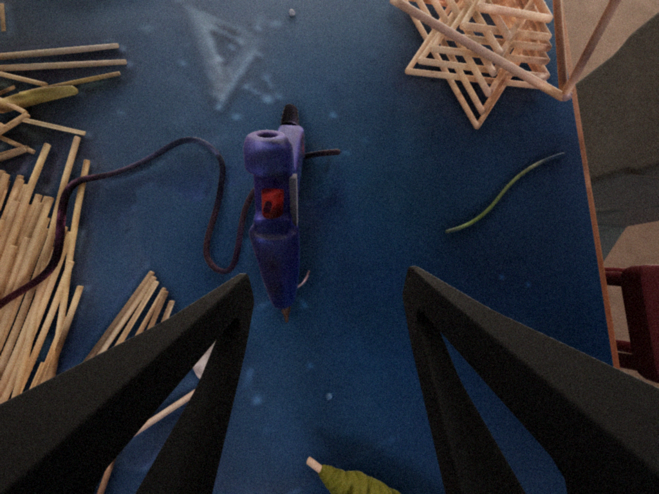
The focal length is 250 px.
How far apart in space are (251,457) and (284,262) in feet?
0.494

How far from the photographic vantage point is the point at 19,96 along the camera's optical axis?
0.197 metres

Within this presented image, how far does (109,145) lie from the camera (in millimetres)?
205

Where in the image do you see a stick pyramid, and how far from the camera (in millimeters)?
(566, 85), 174 millimeters

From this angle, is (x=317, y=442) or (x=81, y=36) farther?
(x=81, y=36)

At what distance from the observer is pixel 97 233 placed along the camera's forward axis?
0.196 metres

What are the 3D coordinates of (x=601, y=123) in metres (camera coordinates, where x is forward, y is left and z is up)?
(0.326, -0.353, 0.161)

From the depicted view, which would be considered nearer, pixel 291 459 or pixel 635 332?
pixel 291 459

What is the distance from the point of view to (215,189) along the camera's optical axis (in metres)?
0.203

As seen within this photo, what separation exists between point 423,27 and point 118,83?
267mm

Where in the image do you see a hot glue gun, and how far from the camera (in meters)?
(282, 166), 0.112 meters

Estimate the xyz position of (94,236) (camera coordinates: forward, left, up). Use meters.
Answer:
(0.195, 0.182, 0.008)

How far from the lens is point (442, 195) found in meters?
0.210

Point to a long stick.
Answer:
[30,53]

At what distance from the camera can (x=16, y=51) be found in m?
0.213

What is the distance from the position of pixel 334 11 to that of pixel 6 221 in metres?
0.314

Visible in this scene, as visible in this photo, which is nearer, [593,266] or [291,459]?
[291,459]

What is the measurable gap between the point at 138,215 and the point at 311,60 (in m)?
0.195

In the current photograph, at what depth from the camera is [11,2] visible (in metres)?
0.219

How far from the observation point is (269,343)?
190 mm

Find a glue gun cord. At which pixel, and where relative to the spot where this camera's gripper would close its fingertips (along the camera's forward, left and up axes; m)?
(175, 143), offset (0.112, 0.124, 0.097)
